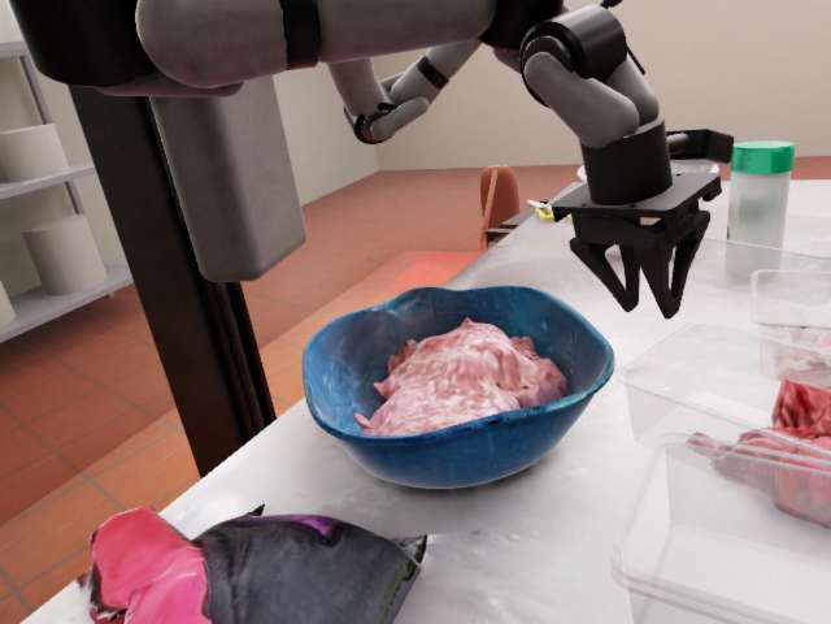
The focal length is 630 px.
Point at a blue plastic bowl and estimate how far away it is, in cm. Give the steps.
Pixel: (477, 456)
Endpoints: (304, 389), (606, 384)
Apparent size = √((606 - 304)² + (389 - 384)²) = 302 px
Actual size ≈ 22.8 cm
Distance from the camera = focal length · actual size / apparent size = 630 · 22.8 / 302 = 47.6 cm
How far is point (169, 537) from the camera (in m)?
0.449
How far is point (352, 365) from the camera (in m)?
0.602
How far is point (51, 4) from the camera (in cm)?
35.2
